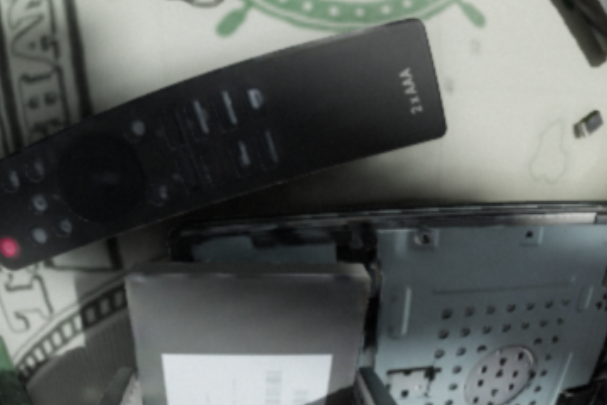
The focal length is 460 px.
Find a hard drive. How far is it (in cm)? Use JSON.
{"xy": [266, 347], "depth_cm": 13.6}
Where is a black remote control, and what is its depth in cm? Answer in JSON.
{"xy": [352, 77], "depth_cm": 13.3}
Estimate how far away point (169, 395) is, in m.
0.145
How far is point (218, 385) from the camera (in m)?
0.143
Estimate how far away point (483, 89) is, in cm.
14.9
